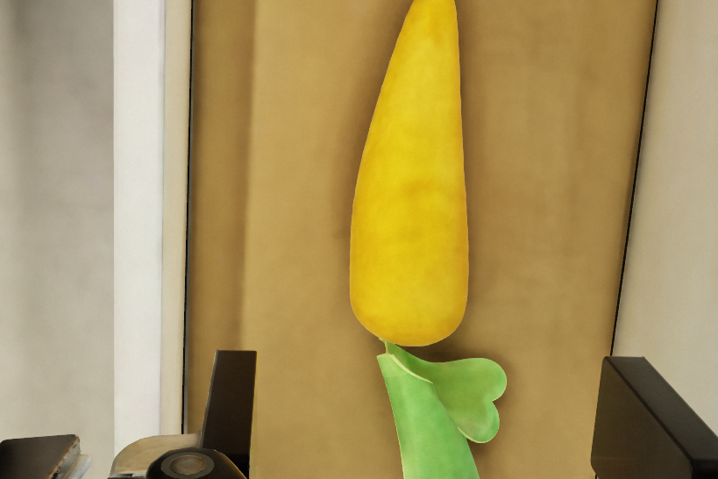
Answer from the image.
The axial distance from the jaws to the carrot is 10.1 centimeters.
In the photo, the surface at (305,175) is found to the left of the gripper.
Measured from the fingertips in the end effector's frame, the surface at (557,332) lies 7.2 centimeters to the right, 5.3 centimeters down and 15.1 centimeters forward.
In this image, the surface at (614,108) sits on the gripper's right.
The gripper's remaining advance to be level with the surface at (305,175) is 13.8 centimeters.
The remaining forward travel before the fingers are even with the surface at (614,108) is 15.6 centimeters.
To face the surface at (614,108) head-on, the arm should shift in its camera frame up.
